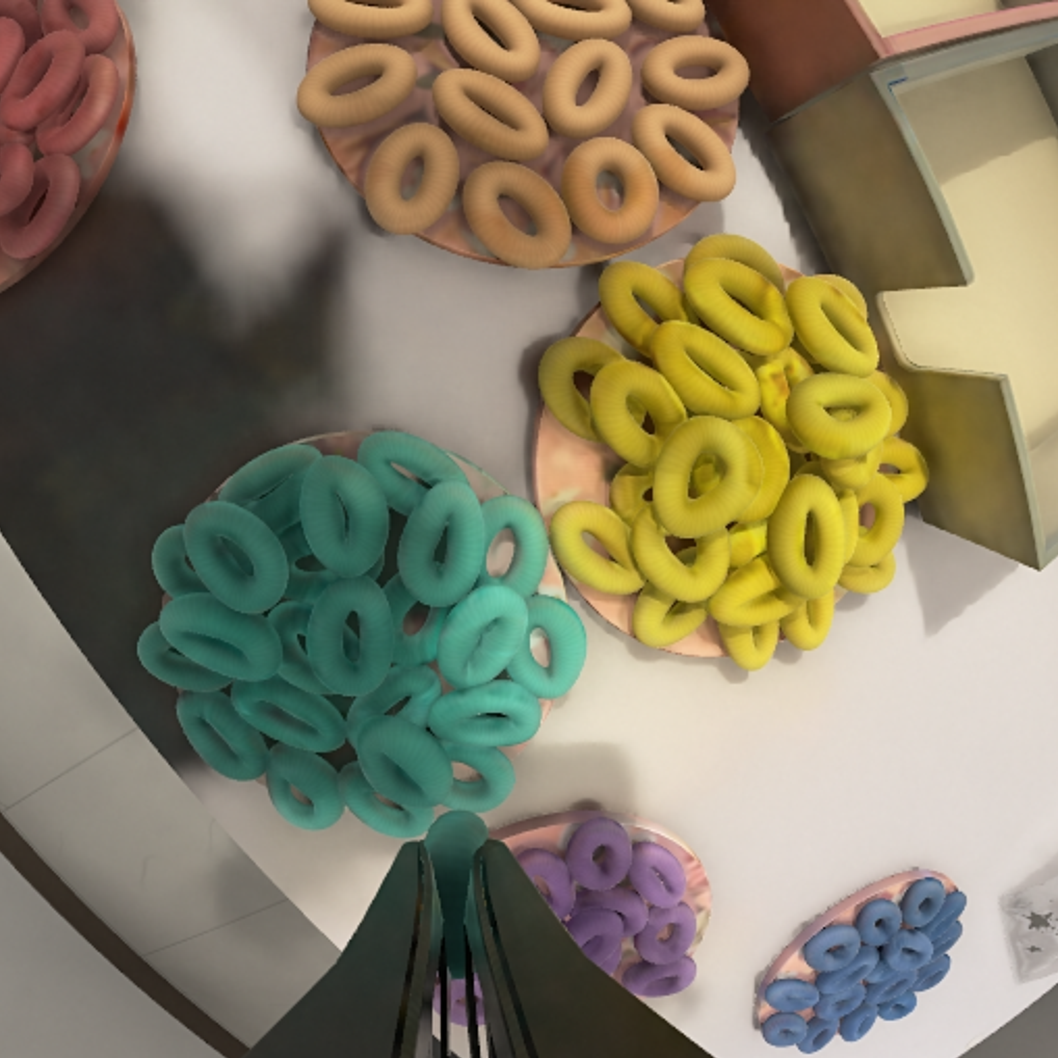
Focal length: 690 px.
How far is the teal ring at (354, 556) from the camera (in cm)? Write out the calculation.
True size ≈ 2.5 cm
Edges: (344, 457), (344, 577)
Size in pixels = 577 - 457 = 120 px
Depth = focal length · true size / size in pixels = 690 · 2.5 / 120 = 14.4 cm
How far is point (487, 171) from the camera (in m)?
0.123
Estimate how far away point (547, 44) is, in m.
0.120
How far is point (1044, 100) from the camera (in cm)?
11.5
